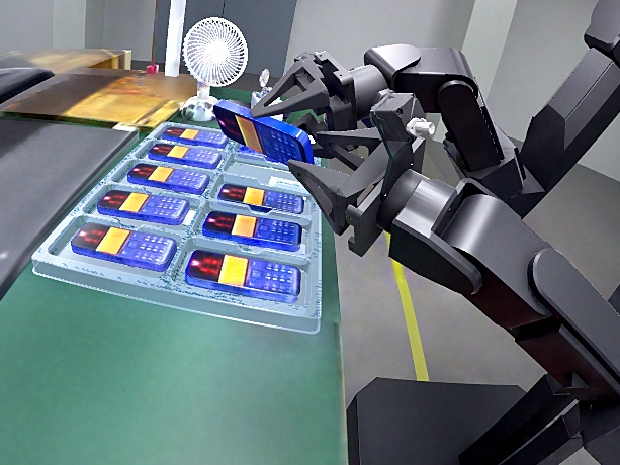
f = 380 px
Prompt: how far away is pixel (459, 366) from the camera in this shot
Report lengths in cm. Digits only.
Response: 135.1

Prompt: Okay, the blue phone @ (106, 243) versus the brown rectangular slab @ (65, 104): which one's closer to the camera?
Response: blue phone

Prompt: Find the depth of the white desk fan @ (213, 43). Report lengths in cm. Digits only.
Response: 74.4

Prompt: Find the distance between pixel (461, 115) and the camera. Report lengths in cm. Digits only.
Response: 40.5

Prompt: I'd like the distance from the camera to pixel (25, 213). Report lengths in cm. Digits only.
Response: 41.4

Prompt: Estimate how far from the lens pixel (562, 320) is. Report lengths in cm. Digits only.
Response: 23.6

